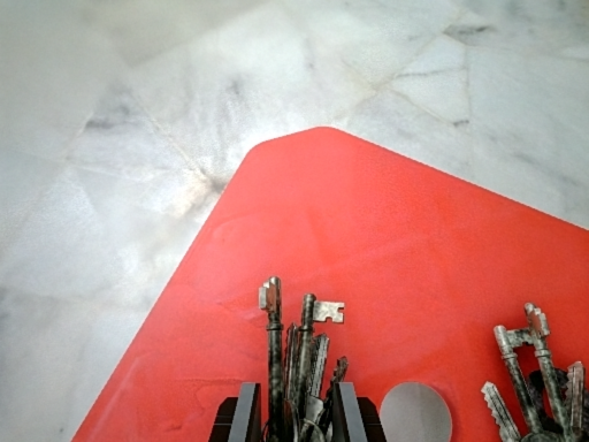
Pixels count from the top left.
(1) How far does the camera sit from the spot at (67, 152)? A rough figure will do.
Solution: About 30 inches
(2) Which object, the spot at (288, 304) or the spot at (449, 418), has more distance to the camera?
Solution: The spot at (449, 418)
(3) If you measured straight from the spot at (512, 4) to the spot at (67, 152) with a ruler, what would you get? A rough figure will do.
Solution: About 39 inches
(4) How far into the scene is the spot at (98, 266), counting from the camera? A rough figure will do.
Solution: About 27 inches
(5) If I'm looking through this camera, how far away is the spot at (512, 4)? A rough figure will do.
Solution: About 39 inches
